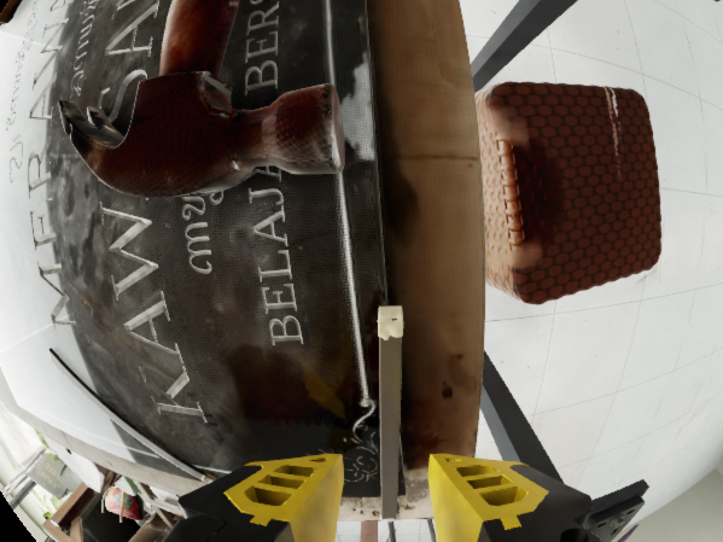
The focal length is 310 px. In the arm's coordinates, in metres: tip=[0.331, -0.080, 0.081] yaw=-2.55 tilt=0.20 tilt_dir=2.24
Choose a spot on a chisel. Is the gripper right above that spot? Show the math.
Chisel: pixel (389, 489)
Going straight down, the gripper lands at: (385, 444)
Offset right in the image ≈ 0.002 m
Offset up in the image ≈ -0.034 m
Image right, in the arm's axes = (cos(yaw), sin(yaw)) = (cos(-2.55), sin(-2.55)) = (-0.830, -0.558)
Image up, in the arm's axes = (-sin(yaw), cos(yaw)) = (0.558, -0.830)
Move = offset right × image right + offset up × image up = 0.002 × (-0.830, -0.558) + (-0.034) × (0.558, -0.830) = (-0.021, 0.027) m
Goal = tip + move = (0.331, -0.080) + (-0.021, 0.027) = (0.310, -0.053) m
Length of the move = √((-0.021)² + 0.027²) = 0.034 m
Lined up (within 0.02 m)? 0.034 ≥ 0.02, so no
